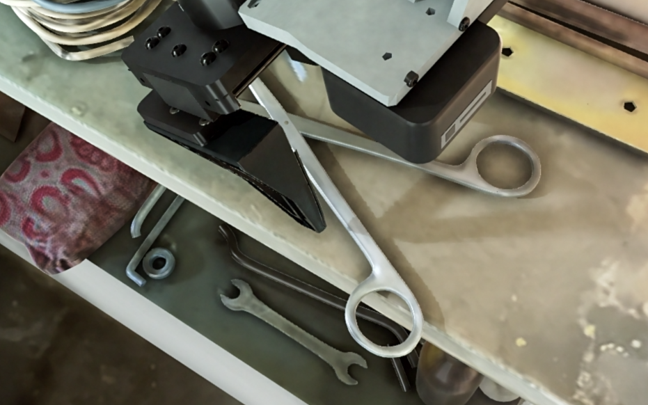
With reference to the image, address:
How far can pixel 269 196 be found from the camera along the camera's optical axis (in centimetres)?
34.5

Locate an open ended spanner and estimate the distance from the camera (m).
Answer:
[244,303], 0.811 m

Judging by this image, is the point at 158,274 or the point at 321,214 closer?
the point at 321,214

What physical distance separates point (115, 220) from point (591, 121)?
0.58m

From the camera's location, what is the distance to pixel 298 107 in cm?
39.1

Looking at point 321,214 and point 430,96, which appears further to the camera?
point 321,214

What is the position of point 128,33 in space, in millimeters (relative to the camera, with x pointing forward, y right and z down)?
(411, -98, -85)

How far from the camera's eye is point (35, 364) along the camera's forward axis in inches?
68.19

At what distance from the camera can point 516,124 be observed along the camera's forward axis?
0.38 metres

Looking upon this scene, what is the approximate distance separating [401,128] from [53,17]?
229 millimetres

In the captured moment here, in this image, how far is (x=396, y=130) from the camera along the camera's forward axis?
0.778 ft

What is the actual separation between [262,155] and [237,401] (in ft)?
4.86

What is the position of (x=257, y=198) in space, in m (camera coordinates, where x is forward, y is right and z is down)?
(0.374, -0.030, -0.002)

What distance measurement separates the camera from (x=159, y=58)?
0.29 m

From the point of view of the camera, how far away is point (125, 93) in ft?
1.30

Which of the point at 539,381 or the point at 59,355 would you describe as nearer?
the point at 539,381

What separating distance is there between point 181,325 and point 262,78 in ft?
1.69

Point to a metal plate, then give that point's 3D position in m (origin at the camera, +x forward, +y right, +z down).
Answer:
(523, 76), at (0.386, 0.094, -0.060)

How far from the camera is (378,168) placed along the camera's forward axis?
0.38m

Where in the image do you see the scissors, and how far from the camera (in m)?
(310, 128), 0.381 m
